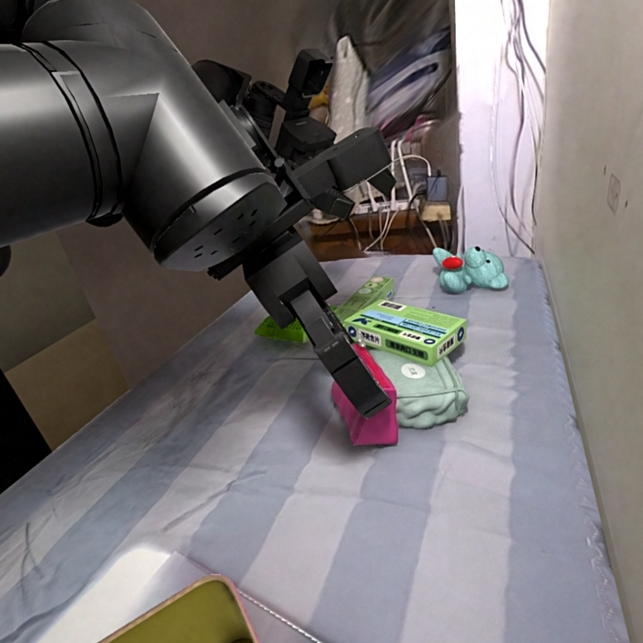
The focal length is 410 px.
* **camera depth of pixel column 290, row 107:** 55.4 cm
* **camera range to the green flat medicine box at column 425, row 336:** 44.6 cm
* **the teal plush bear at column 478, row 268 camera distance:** 62.5 cm
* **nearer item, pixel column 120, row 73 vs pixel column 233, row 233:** Pixel column 120, row 73
